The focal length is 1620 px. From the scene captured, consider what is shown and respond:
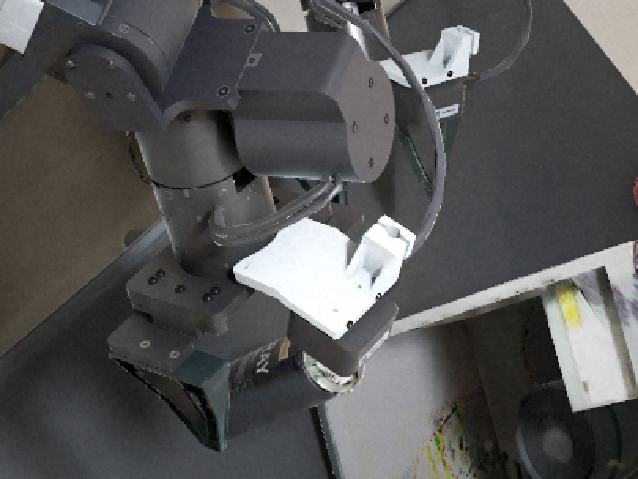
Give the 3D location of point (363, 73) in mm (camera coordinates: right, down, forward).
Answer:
(20, -76, 746)

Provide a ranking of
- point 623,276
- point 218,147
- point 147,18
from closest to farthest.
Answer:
1. point 147,18
2. point 218,147
3. point 623,276

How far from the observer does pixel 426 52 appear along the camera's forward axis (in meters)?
1.147

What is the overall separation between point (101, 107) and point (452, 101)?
0.415 metres

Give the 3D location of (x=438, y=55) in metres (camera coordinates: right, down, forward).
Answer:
(0.083, -0.127, 1.124)

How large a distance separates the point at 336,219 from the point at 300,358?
21.1 cm

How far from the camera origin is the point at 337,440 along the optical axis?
48.17 inches

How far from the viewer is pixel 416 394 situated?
4.184 feet

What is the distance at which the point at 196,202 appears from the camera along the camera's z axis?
796 mm

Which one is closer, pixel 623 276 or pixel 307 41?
pixel 307 41

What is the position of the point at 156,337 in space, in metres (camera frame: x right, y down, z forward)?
(-0.083, 0.050, 0.828)

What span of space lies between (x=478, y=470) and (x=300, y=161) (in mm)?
597

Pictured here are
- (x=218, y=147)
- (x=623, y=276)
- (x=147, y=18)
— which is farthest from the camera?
(x=623, y=276)

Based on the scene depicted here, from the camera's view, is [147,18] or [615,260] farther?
[615,260]

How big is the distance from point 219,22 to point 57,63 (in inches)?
3.22

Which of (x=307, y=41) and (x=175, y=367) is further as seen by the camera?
(x=175, y=367)

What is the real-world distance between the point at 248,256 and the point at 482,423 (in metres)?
0.533

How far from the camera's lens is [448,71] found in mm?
1113

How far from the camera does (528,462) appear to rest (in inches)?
45.97

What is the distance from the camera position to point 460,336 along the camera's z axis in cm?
131.4

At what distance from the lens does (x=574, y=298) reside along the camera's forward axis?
3.316 ft

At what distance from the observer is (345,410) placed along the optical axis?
1234 mm

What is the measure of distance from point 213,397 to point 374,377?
451 millimetres
